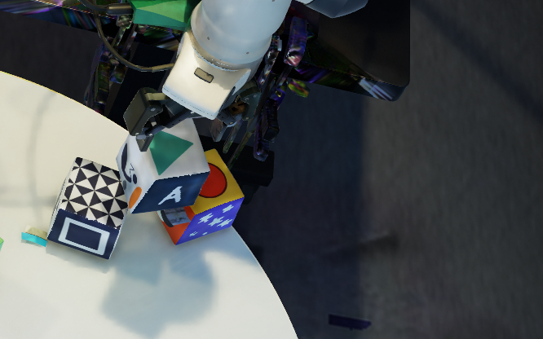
**Question:** Check which of the point at [162, 213] and the point at [412, 167] is farther from the camera.
**Answer:** point at [412, 167]

**Question:** which one is more distant the point at [33, 147] or the point at [331, 336]
**Answer:** point at [331, 336]

**Question:** From the viewpoint of this shot, is the point at [332, 19] under 4ft away? (Y/N)
**Answer:** N

**Question:** What's the straight distance from the point at [331, 336] over to the point at [332, 19]? Give it in feet. Just the number.
**Answer:** 2.7

**Question:** At what distance from the camera does the point at [75, 34] appear? Give it in feet. Just the number.
**Answer:** 10.1

**Question:** quick q: the point at [90, 137] under 20ft from the cam? (Y/N)
**Answer:** Y

**Question:** What's the 3D distance the point at [162, 213] to the point at [90, 137]? Give it in feet. Just the number.
**Answer:** 0.5

